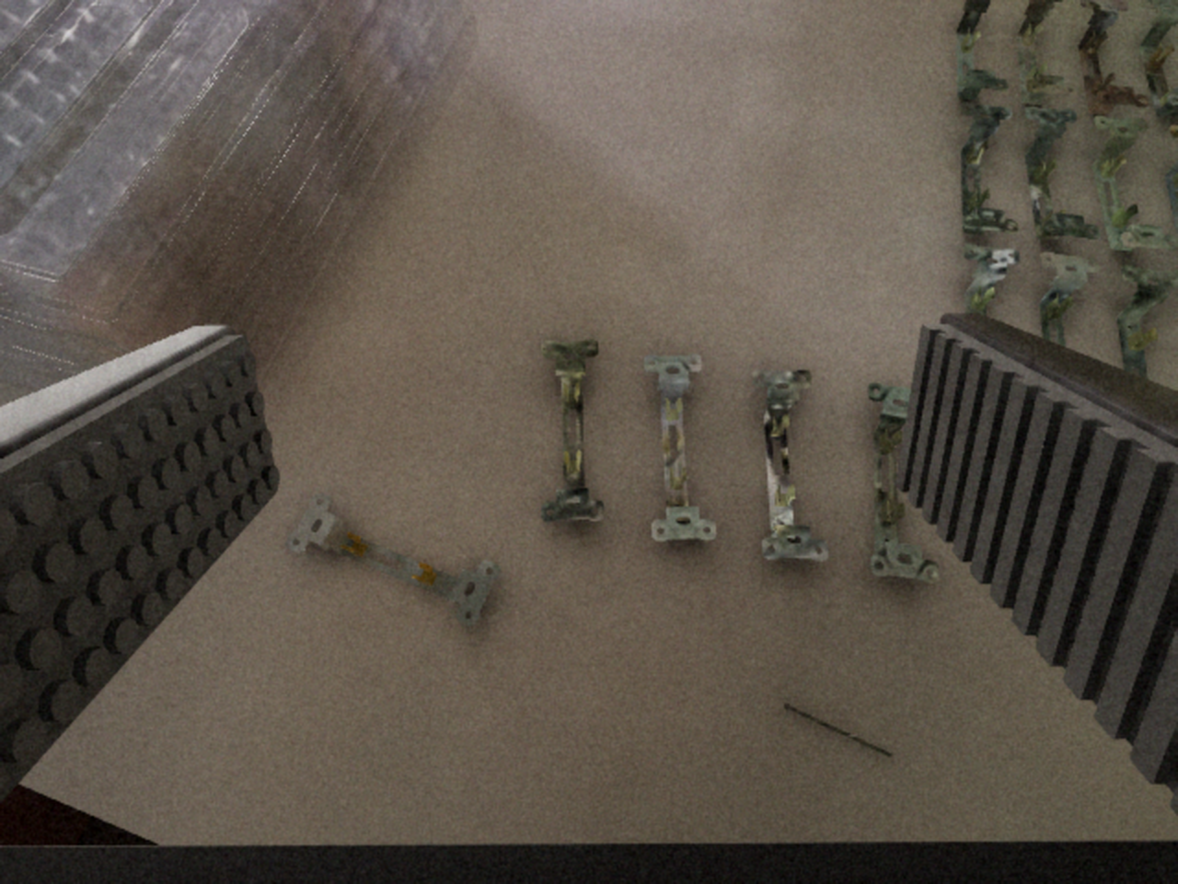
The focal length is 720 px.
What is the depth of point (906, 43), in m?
0.512
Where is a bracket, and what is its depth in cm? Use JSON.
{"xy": [1151, 43], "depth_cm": 50.0}
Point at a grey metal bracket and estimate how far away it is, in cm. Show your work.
Pixel: (418, 569)
Edge pixels: (302, 517), (486, 596)
Size in the image = √((486 − 302)² + (596 − 517)²) = 200 px
True size ≈ 10.0 cm
Depth = focal length × true size ÷ size in the image = 720 × 10.0 ÷ 200 = 36.0 cm
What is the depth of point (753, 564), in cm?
35.9
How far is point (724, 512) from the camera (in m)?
0.371
